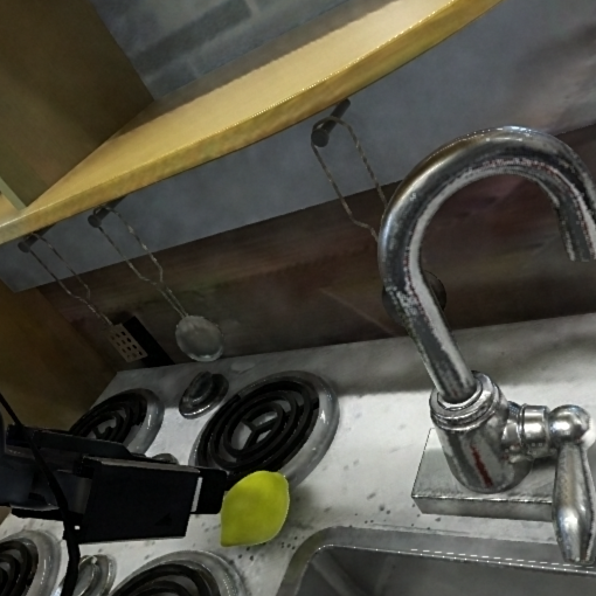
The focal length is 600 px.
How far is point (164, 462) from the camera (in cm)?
28.5
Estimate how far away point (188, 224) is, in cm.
44.9
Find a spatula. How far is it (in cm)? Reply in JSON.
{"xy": [108, 332], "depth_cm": 53.2}
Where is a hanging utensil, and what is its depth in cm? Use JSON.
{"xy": [201, 330], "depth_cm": 48.8}
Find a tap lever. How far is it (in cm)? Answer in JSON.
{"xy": [582, 542], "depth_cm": 26.7}
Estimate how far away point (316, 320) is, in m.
0.52
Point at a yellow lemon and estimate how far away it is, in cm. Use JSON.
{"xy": [245, 526], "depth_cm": 37.8}
